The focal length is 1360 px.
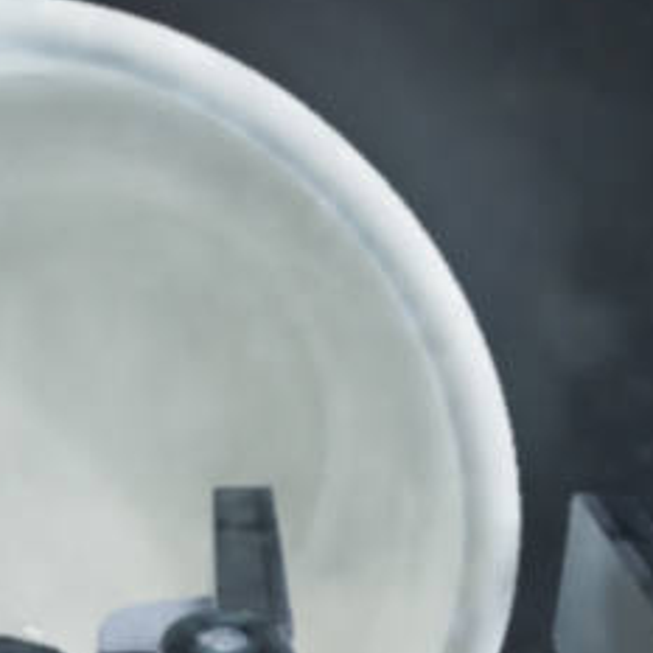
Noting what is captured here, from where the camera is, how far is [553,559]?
9.26 inches

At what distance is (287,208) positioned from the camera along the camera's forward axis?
20.6 centimetres

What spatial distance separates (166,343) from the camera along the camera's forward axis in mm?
227

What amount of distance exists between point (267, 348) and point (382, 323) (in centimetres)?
2.6

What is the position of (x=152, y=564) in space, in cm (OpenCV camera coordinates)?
(-3.0, 4.2, 23.5)

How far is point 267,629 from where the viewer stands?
12.1 cm

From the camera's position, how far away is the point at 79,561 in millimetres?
236

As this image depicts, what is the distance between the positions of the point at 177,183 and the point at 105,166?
1.2 cm

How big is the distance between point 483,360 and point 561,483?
2.97 inches

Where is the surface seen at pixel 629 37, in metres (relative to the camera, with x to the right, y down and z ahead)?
(0.045, -0.042, 0.213)

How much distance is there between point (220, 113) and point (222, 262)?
6.2 cm

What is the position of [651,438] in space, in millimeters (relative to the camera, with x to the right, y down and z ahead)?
(53, 19, 228)

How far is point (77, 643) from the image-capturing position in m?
0.23

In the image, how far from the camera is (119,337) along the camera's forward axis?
0.23 meters

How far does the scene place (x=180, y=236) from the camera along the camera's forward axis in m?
0.22

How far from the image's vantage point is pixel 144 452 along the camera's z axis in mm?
232
